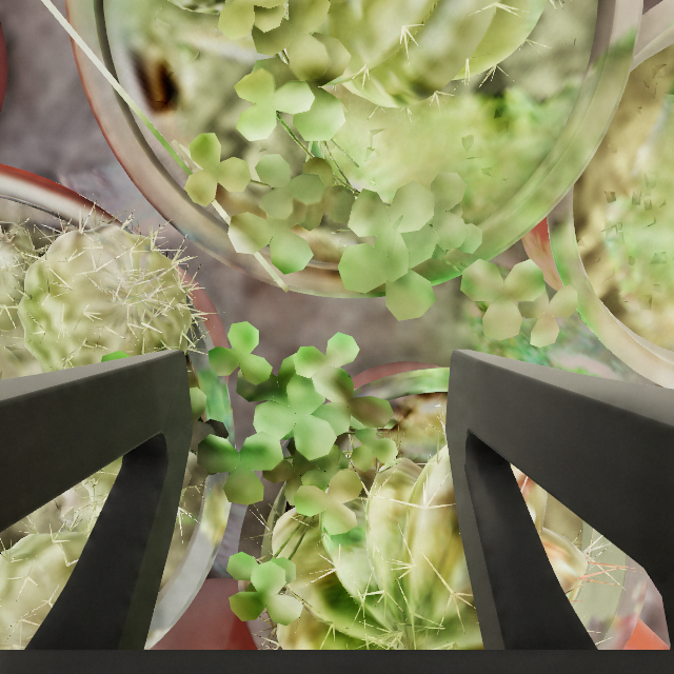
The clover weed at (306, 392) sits 11 cm from the camera.
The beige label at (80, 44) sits 9 cm from the camera.
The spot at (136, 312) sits 11 cm from the camera.
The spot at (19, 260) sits 12 cm from the camera.
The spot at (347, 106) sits 13 cm from the camera.
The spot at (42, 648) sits 7 cm from the camera.
